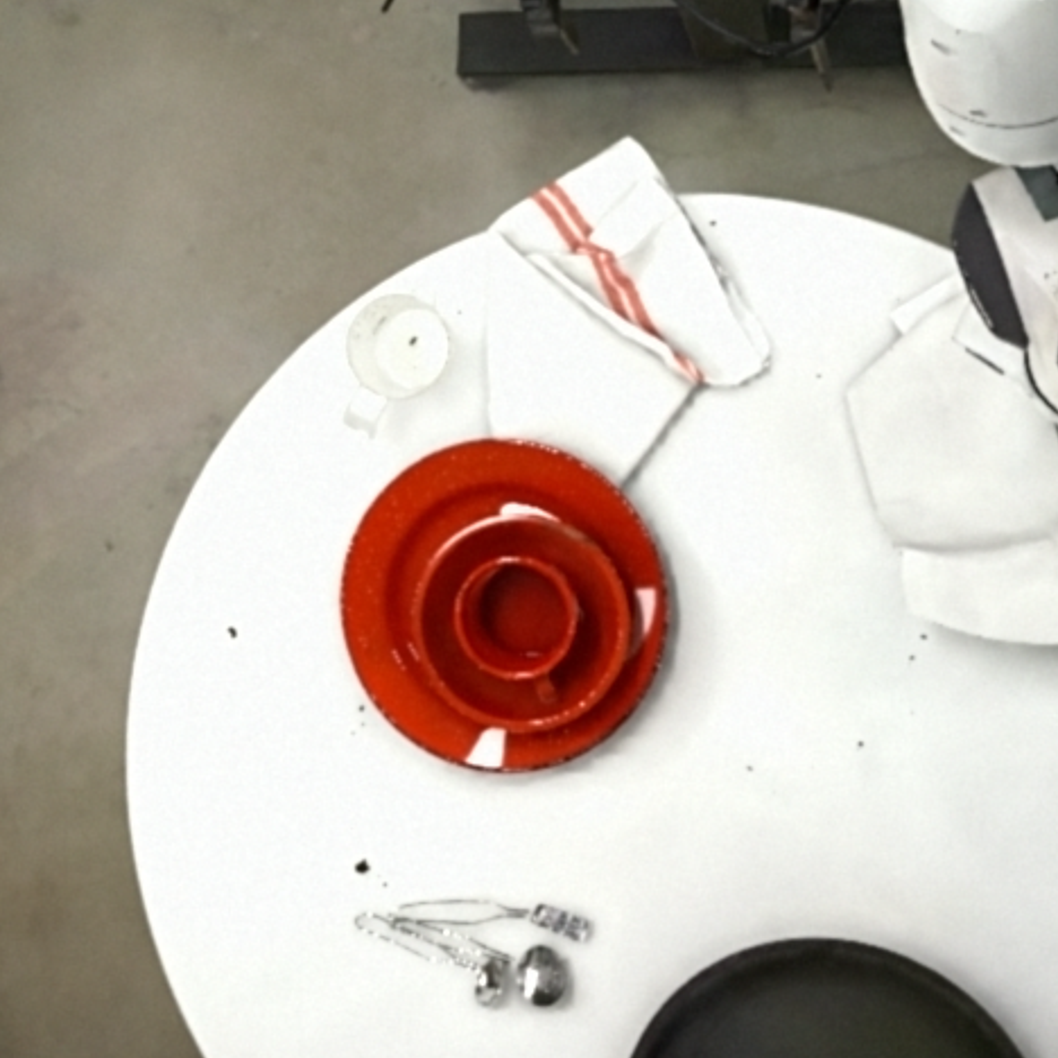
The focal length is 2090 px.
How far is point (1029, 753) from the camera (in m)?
1.569
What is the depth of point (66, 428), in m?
2.558
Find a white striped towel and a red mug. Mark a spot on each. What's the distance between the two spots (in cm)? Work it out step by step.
White striped towel: at (611, 281), depth: about 165.3 cm
Red mug: at (509, 622), depth: about 165.1 cm
Difference in the image plane: about 28.1 cm
Depth difference = 165.3 - 165.1 = 0.2 cm
Total distance = sqrt(difference in the image plane^2 + depth difference^2) = sqrt(28.1^2 + 0.2^2) = 28.1 cm
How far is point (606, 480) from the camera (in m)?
1.626
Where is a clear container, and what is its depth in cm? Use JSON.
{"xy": [419, 315], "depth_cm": 170.3}
